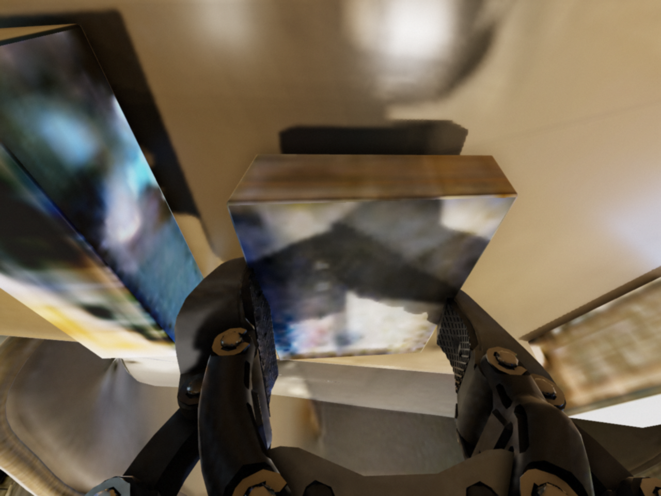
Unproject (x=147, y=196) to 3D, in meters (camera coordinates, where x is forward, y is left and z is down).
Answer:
(0.102, 0.069, -0.020)

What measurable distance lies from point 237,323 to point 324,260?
3.2 cm

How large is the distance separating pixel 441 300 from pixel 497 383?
4.2cm

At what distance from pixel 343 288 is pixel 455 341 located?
4.4cm

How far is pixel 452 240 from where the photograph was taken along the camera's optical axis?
8.1 cm

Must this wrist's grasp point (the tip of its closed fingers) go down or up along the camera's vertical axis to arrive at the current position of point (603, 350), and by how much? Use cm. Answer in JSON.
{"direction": "down", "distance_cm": 4.2}

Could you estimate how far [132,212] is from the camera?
9.4 centimetres

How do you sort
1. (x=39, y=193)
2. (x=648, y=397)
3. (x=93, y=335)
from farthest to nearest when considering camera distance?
(x=648, y=397)
(x=93, y=335)
(x=39, y=193)

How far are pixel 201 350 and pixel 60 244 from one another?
5.1cm

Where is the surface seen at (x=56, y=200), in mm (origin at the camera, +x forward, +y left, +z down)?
(67, 68, -12)

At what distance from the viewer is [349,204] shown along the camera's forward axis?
6.7cm

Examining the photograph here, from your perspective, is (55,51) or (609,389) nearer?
(55,51)

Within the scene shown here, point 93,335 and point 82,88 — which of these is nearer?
point 82,88

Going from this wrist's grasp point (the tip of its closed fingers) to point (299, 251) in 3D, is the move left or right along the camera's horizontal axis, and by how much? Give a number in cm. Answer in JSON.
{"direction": "left", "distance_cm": 2.0}

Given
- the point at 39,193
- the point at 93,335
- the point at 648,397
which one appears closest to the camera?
the point at 39,193

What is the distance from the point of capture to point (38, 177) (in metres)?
0.062

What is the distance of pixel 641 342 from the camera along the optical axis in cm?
14.9

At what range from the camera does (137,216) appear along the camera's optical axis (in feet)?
0.316

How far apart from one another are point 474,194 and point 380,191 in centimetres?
2.4

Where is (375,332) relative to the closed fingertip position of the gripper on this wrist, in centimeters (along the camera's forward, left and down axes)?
(0.1, -1.1, 1.9)

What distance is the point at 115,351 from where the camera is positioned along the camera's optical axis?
0.415 ft

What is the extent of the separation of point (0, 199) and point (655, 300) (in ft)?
0.907

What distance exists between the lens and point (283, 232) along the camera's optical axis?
0.074 meters

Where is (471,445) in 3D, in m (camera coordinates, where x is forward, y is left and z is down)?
(0.079, -0.041, 0.058)

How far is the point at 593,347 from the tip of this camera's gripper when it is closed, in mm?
167

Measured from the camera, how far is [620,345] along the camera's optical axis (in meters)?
0.157

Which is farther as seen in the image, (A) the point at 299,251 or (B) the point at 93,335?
(B) the point at 93,335
